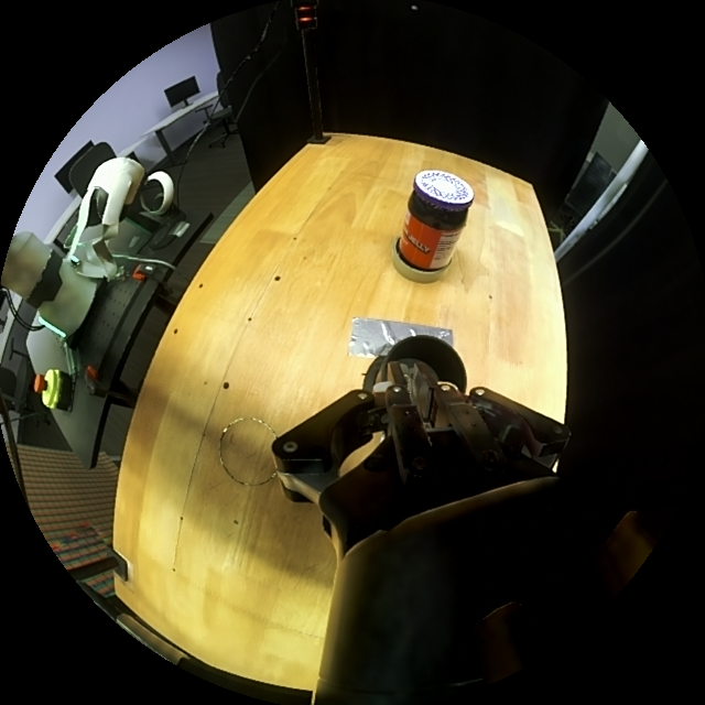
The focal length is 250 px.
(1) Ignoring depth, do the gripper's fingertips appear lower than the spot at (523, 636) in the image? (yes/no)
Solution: no
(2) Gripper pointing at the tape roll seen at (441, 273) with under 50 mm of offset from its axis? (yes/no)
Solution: no
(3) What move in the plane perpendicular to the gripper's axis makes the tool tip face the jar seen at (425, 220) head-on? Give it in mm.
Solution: right: 36, up: 123
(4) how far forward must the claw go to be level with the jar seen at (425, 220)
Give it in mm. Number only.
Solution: 106
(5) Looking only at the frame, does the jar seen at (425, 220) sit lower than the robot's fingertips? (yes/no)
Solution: no
